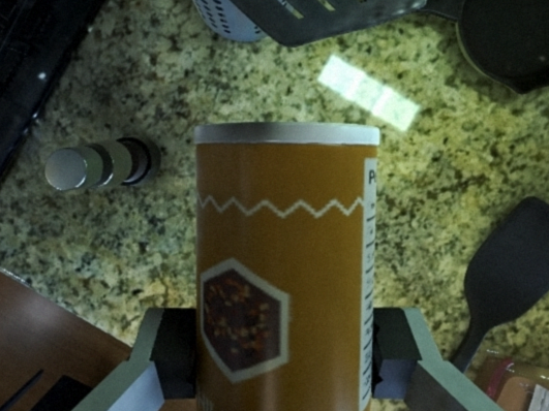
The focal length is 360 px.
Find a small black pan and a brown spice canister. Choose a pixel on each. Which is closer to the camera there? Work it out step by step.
Small black pan: pixel (499, 9), depth ~ 41.2 cm
Brown spice canister: pixel (271, 241), depth ~ 7.7 cm
Comparison: 7.7 < 41.2
Closer to the camera: brown spice canister
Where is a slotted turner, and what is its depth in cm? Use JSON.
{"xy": [385, 7], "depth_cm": 16.4}
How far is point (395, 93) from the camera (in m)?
0.420
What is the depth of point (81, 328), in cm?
135.1
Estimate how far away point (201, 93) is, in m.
0.420
